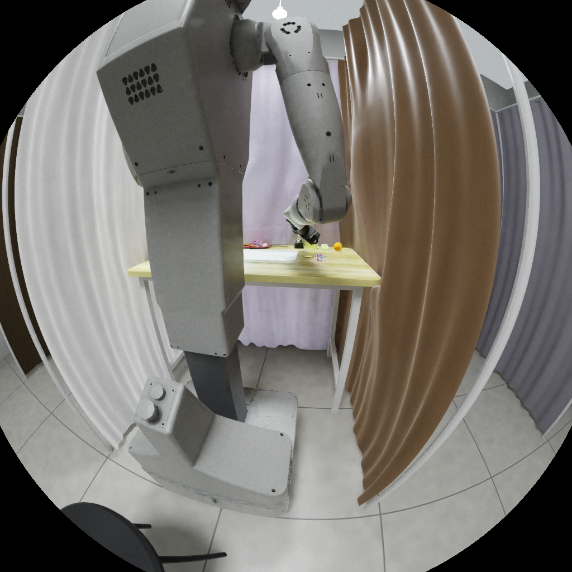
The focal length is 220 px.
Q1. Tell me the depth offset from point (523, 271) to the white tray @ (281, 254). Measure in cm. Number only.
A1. 85

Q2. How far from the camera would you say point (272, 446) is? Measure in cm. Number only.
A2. 48

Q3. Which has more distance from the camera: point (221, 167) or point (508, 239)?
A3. point (508, 239)

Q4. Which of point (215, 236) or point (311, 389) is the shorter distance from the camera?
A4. point (215, 236)

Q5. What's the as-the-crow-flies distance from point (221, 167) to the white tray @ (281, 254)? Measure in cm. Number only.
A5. 67

